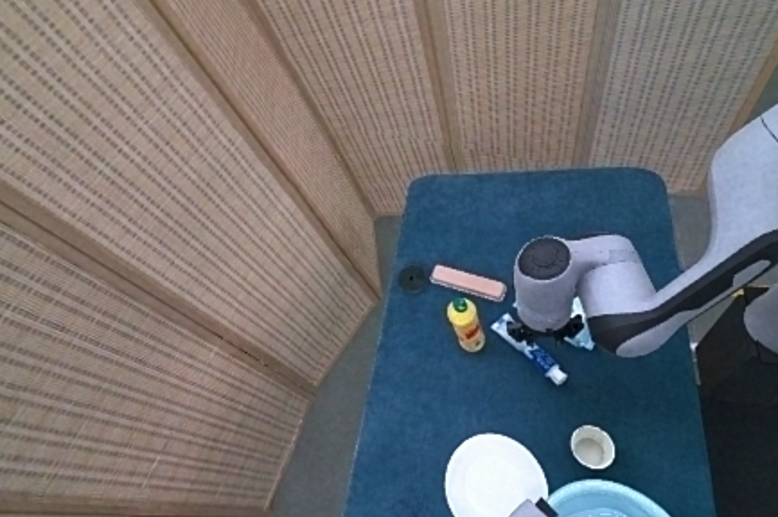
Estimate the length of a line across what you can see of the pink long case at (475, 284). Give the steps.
Real size ≈ 19.3 cm
Endpoints: (433, 272), (503, 292)
Apparent size = √((503 - 433)² + (292 - 272)²) = 73 px
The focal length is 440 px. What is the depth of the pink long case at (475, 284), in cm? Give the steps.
Distance = focal length · real size / apparent size = 440 · 19.3 / 73 = 116.3 cm
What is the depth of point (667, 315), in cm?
54.4
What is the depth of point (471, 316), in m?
0.943
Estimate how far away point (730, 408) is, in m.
1.356
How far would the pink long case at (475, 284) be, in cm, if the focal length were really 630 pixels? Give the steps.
Distance = focal length · real size / apparent size = 630 · 19.3 / 73 = 166.6 cm
